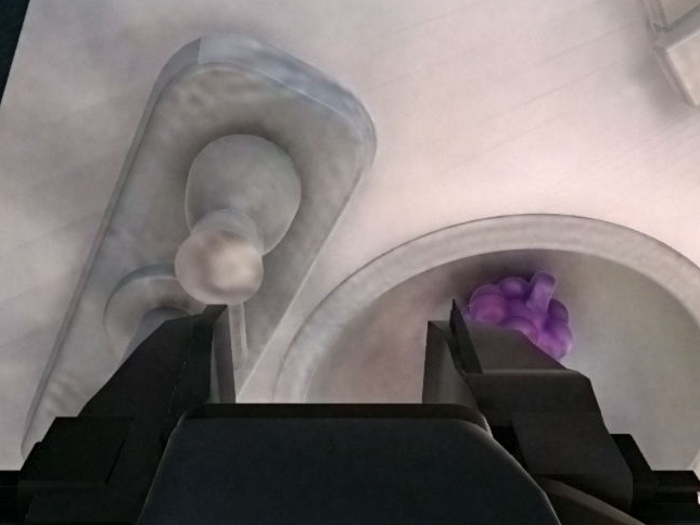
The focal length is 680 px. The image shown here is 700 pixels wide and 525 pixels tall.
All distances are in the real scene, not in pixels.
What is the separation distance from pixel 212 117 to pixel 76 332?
0.08 meters

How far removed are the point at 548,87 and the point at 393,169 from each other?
46mm

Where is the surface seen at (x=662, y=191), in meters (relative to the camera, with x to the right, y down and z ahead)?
(0.088, -0.020, 0.196)

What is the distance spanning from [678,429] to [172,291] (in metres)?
0.19

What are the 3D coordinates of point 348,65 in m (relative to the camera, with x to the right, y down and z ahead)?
(0.000, -0.051, 0.178)

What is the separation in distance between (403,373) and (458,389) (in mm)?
189

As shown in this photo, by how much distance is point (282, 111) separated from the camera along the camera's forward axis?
168 millimetres

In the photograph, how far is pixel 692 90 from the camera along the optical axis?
0.16 metres

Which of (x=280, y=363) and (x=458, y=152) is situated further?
(x=280, y=363)

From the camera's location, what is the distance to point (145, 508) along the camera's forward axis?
1.78 inches

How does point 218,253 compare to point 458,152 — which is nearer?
point 218,253

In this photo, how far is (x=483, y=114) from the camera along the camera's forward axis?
0.606 feet

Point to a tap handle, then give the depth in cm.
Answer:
(226, 225), 13.5 cm

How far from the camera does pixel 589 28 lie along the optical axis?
0.17m

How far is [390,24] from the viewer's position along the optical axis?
173mm

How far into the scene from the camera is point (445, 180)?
19.4 cm

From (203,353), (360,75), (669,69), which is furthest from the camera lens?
(360,75)

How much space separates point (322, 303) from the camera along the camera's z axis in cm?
21.1
